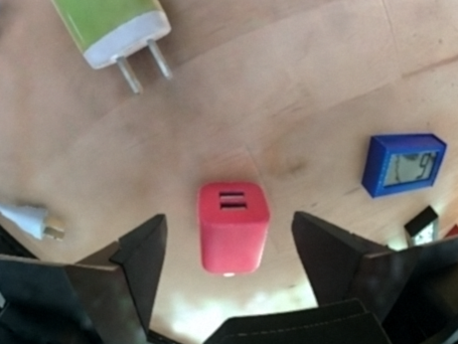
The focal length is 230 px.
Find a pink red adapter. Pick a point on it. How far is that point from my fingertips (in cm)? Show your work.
Where the fingertips would meet: at (232, 224), depth ≈ 11.0 cm
Pink red adapter: at (227, 241), depth ≈ 10.1 cm
Ahead = object depth − fingertip depth = 10.1 − 11.0 = -0.9 cm
Right of the fingertips ≈ -0.3 cm
Down from the fingertips ≈ 0.7 cm
Straight-line distance = √(ahead² + right² + down²) = √((-0.9)² + (-0.3)² + 0.7²) = 1.2 cm
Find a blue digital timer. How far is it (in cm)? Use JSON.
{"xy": [388, 154], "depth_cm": 9.2}
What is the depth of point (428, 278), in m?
0.035
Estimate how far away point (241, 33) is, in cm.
7.5
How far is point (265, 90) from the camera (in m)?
0.091
